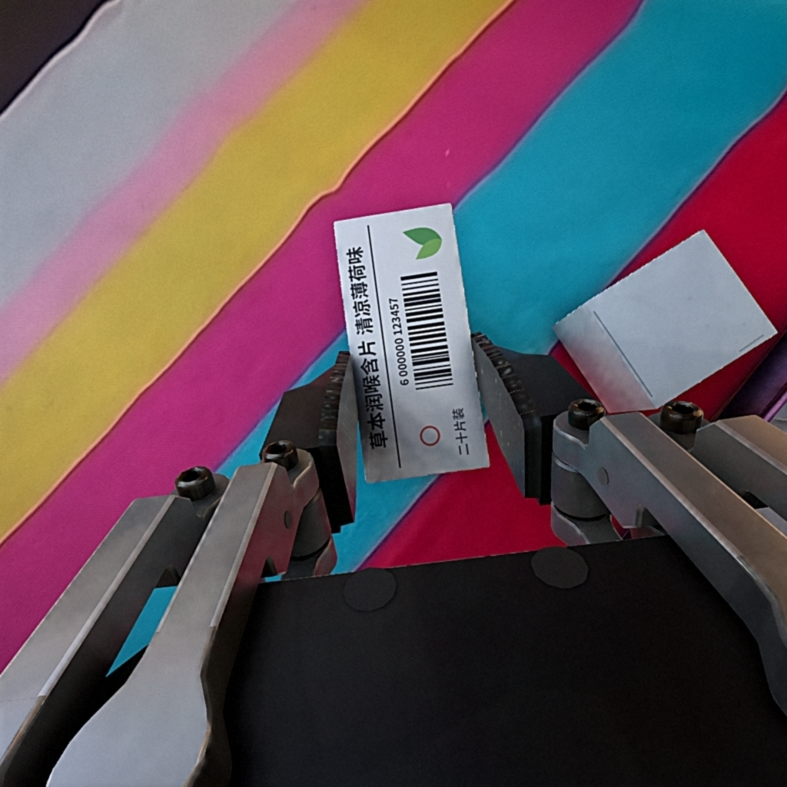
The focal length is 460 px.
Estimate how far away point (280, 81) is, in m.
0.191
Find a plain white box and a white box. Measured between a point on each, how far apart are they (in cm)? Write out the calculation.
Plain white box: pixel (679, 314), depth ≈ 14.2 cm
White box: pixel (390, 370), depth ≈ 12.4 cm
Difference in the image plane ≈ 9.1 cm
Depth difference = 14.2 - 12.4 = 1.8 cm
Distance = √(difference in the image plane² + depth difference²) = √(9.1² + 1.8²) = 9.3 cm
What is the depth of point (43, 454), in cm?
17.9
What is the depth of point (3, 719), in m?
0.035
